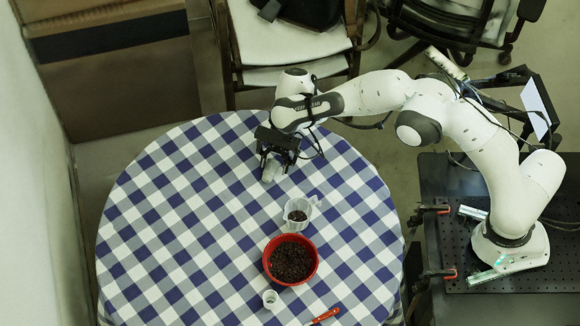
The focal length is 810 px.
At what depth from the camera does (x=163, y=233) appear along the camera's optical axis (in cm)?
241.5

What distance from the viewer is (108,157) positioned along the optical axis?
11.050 ft

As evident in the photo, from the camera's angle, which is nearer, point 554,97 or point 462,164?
point 462,164

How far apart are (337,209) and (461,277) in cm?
42.1

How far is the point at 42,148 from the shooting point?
105.93 inches

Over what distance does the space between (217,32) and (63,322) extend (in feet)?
3.931

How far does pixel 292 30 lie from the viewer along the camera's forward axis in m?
3.004

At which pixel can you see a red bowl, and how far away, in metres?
(290, 236), 2.369 metres

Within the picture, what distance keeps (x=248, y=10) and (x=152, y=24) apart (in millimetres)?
394

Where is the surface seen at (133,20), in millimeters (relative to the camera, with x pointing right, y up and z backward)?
(-540, 495, -2810)

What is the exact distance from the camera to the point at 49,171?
2742mm

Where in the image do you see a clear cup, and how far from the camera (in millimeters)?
(307, 210), 2421 millimeters

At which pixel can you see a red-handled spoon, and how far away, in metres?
(331,313), 2.302 metres

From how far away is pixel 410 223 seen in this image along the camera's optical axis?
247.5 cm

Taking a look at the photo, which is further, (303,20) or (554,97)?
(554,97)

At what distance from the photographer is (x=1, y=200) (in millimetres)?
1936

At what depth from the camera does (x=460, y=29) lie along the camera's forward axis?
3.075 meters

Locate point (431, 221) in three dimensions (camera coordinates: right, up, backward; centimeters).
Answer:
(42.1, -17.2, -240.9)

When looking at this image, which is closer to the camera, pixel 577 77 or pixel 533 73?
pixel 533 73

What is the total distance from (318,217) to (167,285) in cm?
49.3
